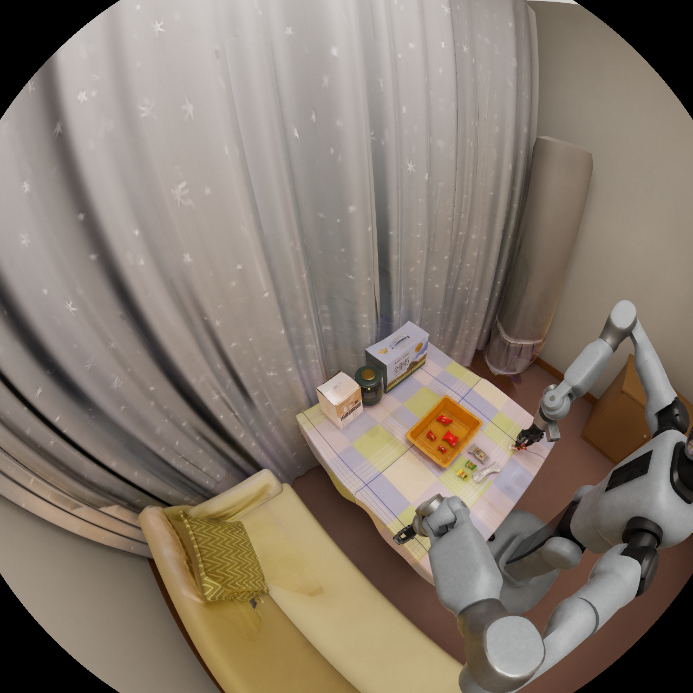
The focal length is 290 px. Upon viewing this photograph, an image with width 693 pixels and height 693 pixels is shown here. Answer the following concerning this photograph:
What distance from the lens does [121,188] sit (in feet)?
1.400

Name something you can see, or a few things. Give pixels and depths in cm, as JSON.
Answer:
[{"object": "orange plastic tray", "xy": [459, 426], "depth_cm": 107.5}, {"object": "green zigzag cushion", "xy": [223, 550], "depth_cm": 85.6}, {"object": "milk carton box", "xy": [410, 340], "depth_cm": 118.8}]

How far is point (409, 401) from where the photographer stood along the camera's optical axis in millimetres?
1190

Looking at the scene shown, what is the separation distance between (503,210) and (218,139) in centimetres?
141.1

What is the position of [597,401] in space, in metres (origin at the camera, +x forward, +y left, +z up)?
(1.634, -2.019, -0.445)

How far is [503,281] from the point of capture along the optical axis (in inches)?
69.68

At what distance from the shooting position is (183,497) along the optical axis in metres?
1.072

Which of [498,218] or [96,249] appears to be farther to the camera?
[498,218]

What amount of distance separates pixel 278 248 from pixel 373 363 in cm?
61.6

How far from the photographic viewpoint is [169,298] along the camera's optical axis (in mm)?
654

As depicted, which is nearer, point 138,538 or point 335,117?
point 335,117

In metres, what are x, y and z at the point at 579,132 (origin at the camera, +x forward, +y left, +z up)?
(0.937, -1.375, 1.263)

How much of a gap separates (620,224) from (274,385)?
7.018 feet

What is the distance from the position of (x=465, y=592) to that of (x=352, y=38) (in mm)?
1188

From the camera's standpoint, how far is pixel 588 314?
1522 millimetres

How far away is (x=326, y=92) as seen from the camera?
1.785ft

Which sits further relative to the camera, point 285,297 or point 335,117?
point 285,297

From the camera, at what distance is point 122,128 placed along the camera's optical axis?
351mm
